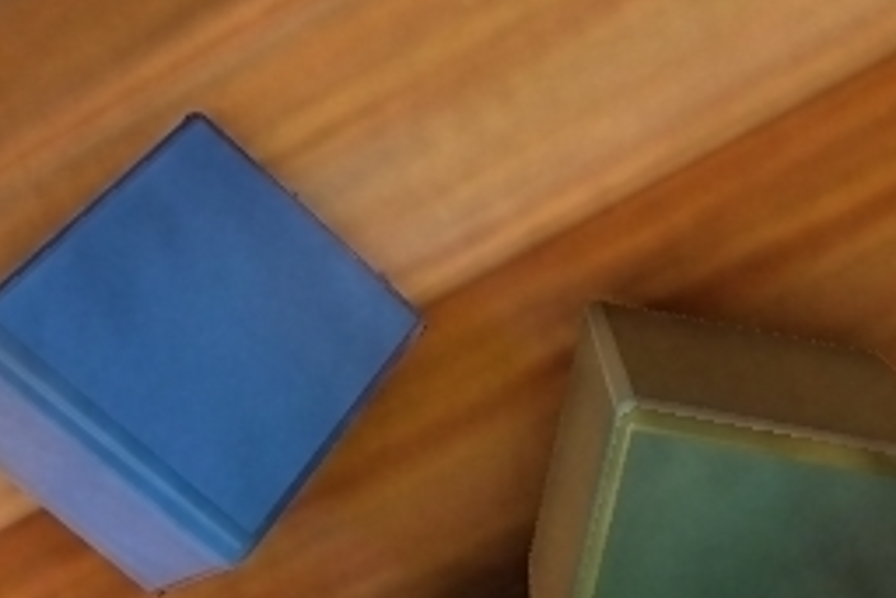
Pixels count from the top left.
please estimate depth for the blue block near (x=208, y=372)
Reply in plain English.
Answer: Around 9.1 centimeters.
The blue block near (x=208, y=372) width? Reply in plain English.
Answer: Something like 2.9 centimeters.
